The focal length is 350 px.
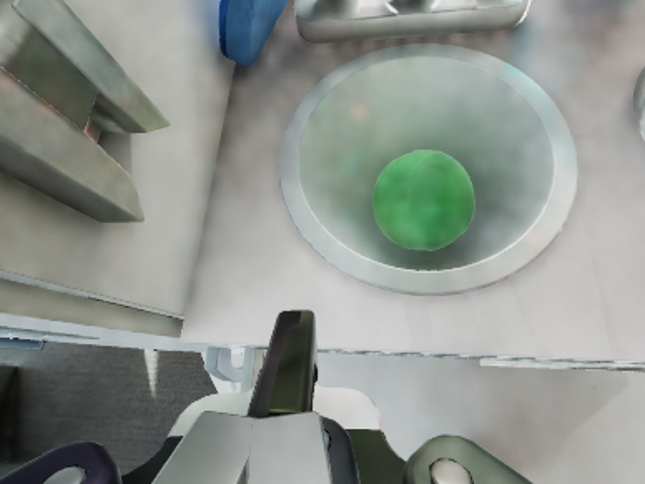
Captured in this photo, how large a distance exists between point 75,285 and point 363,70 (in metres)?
0.196

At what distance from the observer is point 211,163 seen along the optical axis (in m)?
0.216

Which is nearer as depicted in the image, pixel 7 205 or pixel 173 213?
pixel 7 205

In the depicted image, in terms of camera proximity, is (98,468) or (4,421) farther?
(4,421)

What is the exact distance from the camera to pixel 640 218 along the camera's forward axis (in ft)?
0.552

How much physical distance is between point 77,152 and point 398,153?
0.697 feet

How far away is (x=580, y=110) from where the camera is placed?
0.192 meters

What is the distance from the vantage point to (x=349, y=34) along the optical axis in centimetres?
23.0

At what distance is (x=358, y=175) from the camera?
0.260m

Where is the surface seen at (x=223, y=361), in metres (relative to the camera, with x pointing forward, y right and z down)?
(0.312, -0.084, 0.102)

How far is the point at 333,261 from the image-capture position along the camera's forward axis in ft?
0.603

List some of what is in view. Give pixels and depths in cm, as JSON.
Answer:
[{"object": "green ball", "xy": [436, 202], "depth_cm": 19.4}]

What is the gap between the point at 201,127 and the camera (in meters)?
0.203

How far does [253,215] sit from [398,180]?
8.7 cm

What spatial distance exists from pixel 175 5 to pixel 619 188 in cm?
24.5

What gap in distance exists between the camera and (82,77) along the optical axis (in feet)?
0.331

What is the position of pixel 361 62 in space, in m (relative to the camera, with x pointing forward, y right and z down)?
(0.225, 0.026, -0.120)

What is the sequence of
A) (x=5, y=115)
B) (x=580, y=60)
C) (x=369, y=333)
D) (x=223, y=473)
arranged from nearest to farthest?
(x=223, y=473)
(x=5, y=115)
(x=369, y=333)
(x=580, y=60)
